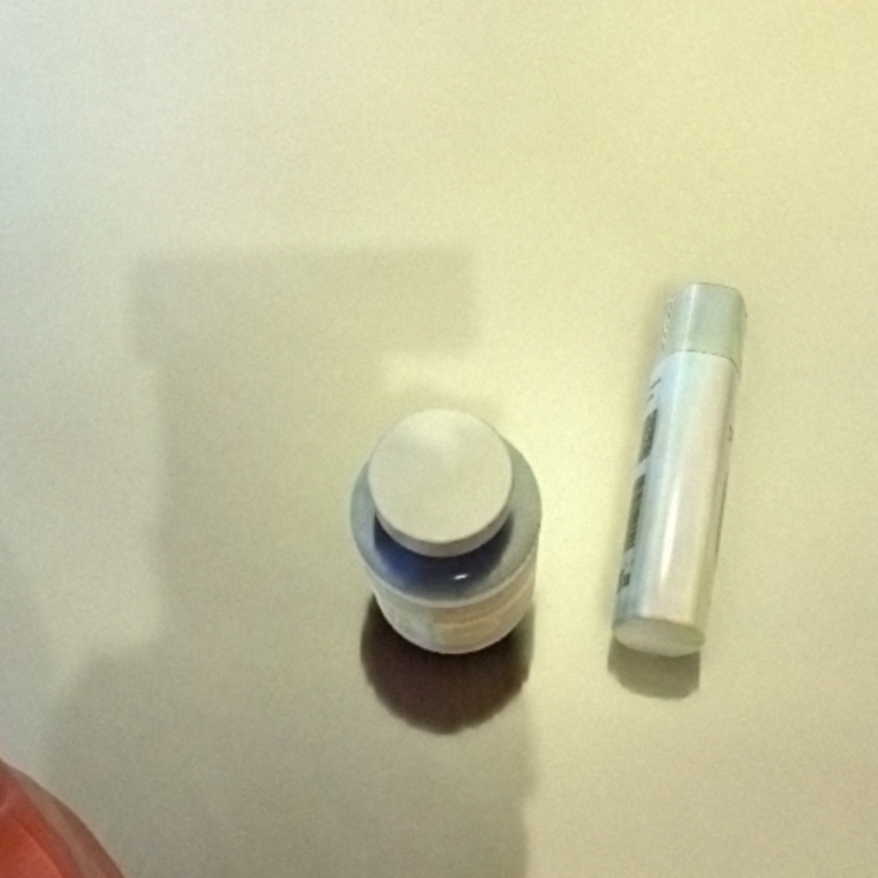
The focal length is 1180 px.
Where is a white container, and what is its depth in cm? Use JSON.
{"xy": [691, 431], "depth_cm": 37.7}
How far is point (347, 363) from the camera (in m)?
0.44
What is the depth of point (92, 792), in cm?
38.0
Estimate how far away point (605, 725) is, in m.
0.39
